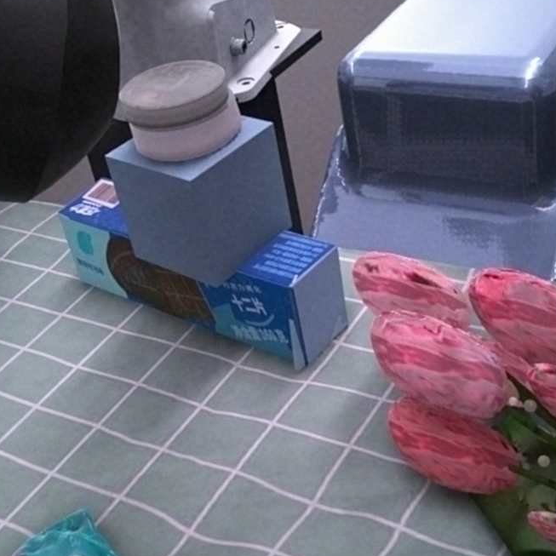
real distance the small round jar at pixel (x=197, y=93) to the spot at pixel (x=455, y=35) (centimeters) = 41.9
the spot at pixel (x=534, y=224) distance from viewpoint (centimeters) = 87.1
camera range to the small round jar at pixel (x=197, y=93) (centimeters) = 54.2
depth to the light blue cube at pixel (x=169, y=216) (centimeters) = 57.3
